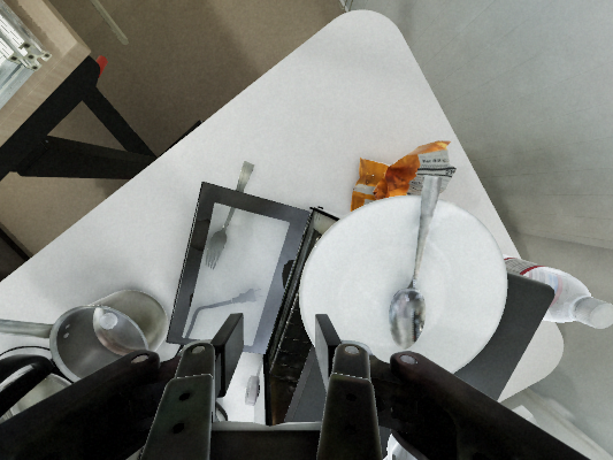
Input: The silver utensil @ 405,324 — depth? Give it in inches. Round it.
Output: 8
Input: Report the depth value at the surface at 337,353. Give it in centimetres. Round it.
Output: 8
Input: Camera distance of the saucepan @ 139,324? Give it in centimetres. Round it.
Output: 33
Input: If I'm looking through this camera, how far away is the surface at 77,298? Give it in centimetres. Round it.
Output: 38
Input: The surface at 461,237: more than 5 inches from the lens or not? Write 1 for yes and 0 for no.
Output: 1
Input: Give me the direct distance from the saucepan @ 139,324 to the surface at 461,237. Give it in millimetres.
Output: 440
